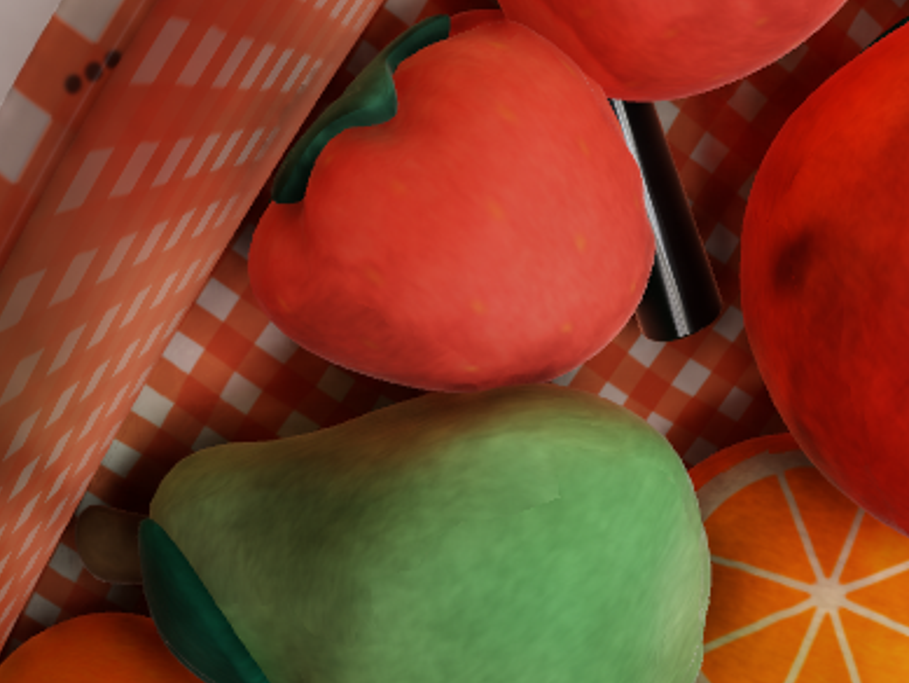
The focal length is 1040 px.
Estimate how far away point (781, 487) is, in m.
0.155
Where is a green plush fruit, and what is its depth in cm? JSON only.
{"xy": [349, 574], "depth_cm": 11.1}
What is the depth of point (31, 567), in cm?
13.6
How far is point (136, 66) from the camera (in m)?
0.064
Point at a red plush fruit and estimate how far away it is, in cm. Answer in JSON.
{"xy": [414, 267], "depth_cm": 11.2}
